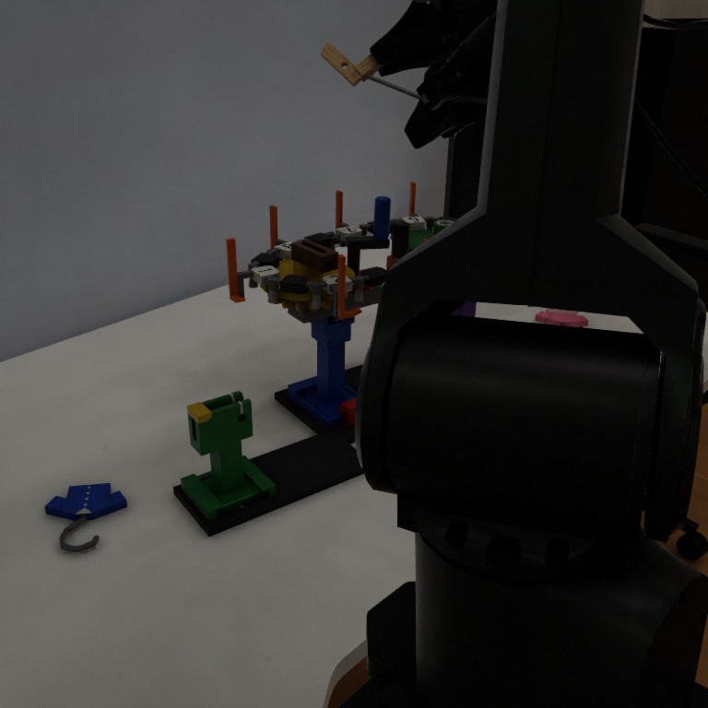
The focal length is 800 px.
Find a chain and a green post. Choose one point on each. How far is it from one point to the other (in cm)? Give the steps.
Chain: pixel (267, 263), depth: about 72.6 cm
Green post: pixel (228, 484), depth: about 66.1 cm
Difference across the image: about 19.3 cm
Depth difference = 72.6 - 66.1 = 6.5 cm
Straight-line distance = sqrt(difference across the image^2 + depth difference^2) = sqrt(19.3^2 + 6.5^2) = 20.4 cm
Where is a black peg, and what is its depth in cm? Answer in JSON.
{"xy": [401, 248], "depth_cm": 77.6}
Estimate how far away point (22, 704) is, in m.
0.496
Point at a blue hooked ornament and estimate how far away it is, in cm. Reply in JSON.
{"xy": [97, 501], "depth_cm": 66.4}
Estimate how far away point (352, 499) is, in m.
0.686
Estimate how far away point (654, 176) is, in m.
2.178
